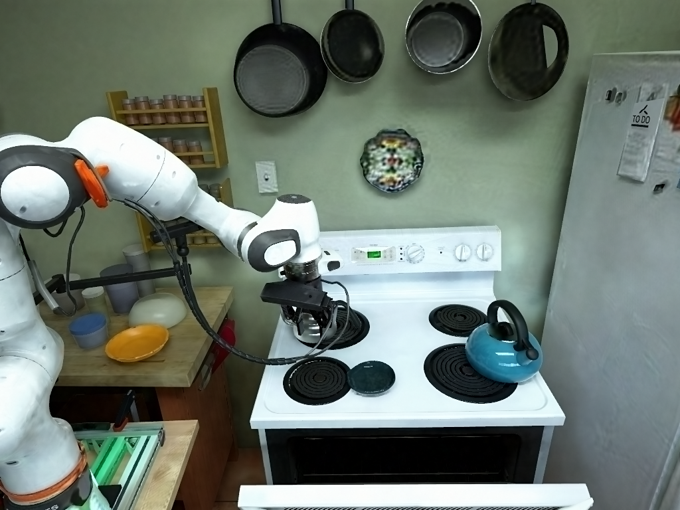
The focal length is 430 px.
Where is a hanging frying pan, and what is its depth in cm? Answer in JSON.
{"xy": [277, 80], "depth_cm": 131.2}
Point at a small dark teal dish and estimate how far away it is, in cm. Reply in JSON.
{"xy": [371, 381], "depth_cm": 115.5}
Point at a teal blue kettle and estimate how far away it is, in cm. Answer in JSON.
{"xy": [530, 354], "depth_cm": 103.6}
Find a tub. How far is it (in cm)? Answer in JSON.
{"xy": [95, 331], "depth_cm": 133.9}
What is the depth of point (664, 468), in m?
1.005
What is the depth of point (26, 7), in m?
1.339
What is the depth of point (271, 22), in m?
1.339
